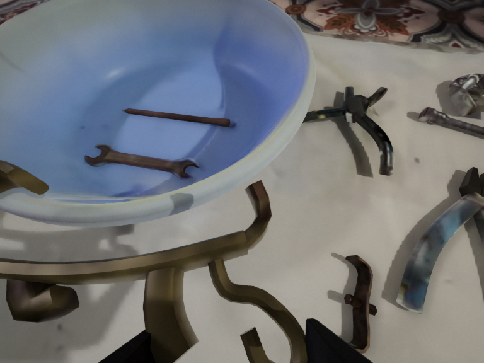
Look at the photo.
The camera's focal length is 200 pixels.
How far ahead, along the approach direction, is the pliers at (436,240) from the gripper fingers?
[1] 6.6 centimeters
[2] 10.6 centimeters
2
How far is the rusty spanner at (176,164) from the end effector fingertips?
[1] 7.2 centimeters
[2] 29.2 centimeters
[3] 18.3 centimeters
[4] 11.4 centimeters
3
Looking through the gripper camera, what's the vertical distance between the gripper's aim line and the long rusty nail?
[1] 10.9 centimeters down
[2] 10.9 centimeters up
2
